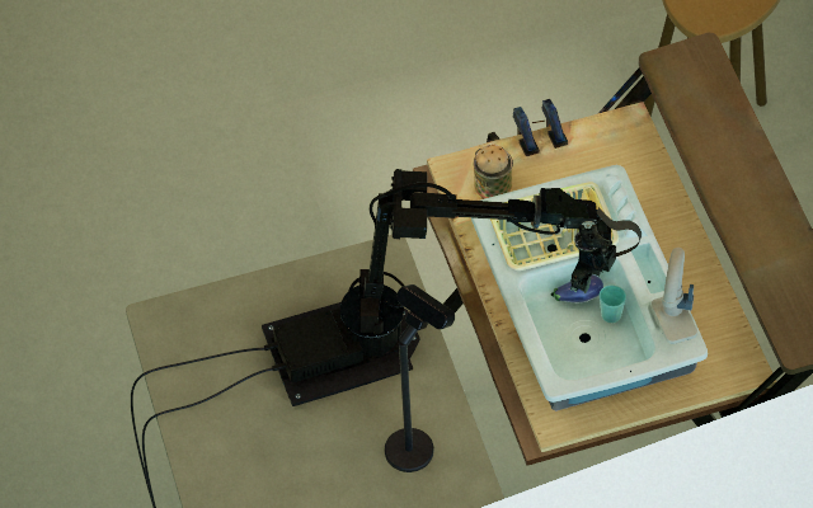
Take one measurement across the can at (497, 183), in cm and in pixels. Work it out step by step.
True span ≈ 6.2 cm
Opposite edges: (474, 183), (511, 183)
Apparent span = 511 - 474 = 37 px
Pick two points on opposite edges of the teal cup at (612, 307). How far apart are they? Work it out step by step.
True span ≈ 6.0 cm
Opposite edges: (612, 284), (612, 322)
Apparent span = 322 - 284 = 38 px
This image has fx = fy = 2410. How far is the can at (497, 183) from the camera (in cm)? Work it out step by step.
Distance = focal length * true span / apparent span = 2410 * 6.2 / 37 = 403.8 cm
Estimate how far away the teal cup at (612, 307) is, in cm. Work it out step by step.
Distance = focal length * true span / apparent span = 2410 * 6.0 / 38 = 380.5 cm
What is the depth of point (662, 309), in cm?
371.3
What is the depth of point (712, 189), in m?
3.837
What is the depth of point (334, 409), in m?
3.754
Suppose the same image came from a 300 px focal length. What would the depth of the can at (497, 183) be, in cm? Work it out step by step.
Distance = focal length * true span / apparent span = 300 * 6.2 / 37 = 50.3 cm
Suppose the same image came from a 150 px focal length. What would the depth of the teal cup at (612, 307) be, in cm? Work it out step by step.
Distance = focal length * true span / apparent span = 150 * 6.0 / 38 = 23.7 cm
